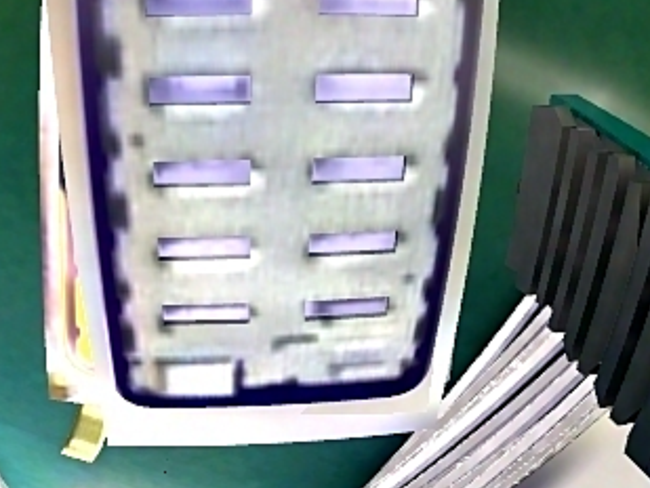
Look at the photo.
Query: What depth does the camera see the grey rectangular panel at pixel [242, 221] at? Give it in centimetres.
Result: It's 13.1 centimetres away.
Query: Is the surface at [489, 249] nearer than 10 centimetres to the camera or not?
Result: Nope
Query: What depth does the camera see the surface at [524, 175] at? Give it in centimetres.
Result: The camera is 8.2 centimetres from the surface at [524, 175].
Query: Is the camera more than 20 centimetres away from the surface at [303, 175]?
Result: Nope
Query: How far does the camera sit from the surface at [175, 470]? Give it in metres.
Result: Roughly 0.329 metres.
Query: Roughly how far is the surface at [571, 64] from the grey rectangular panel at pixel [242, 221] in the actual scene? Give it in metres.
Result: I'd say 0.174 metres.
